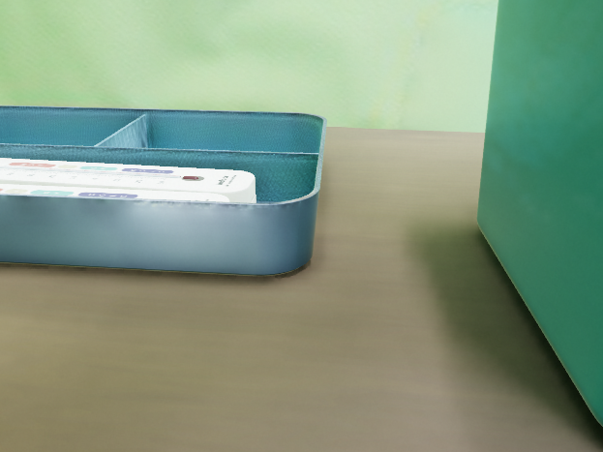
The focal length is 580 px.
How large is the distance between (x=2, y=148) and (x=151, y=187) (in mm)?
91

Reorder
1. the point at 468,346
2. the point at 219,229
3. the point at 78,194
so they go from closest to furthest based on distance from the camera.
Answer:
the point at 468,346 < the point at 219,229 < the point at 78,194

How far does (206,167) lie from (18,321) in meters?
0.12

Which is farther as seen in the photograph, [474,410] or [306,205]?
[306,205]

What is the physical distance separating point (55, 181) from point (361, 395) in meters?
0.16

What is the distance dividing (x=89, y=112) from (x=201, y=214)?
18.5cm

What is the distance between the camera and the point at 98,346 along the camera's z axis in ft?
0.53

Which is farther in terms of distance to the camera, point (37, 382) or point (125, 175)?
point (125, 175)

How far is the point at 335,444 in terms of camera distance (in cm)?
12.9

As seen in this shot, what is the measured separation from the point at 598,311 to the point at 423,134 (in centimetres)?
29.6

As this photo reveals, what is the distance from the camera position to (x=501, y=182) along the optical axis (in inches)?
8.07

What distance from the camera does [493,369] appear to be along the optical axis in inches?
6.21

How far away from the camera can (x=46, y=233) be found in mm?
201

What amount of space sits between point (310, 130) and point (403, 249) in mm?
125

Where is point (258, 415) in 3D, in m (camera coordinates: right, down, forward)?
(-0.010, 0.046, 0.137)

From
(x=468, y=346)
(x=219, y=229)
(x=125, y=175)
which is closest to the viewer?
(x=468, y=346)

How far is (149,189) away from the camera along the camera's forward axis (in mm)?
234

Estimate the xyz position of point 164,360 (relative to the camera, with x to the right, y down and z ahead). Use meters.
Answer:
(-0.038, 0.037, 0.157)

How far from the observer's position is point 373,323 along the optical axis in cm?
17.8

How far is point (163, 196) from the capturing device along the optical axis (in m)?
0.22

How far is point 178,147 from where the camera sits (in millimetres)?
344

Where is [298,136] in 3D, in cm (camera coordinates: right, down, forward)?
(-0.2, -5.2, 33.7)

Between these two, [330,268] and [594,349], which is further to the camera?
[330,268]
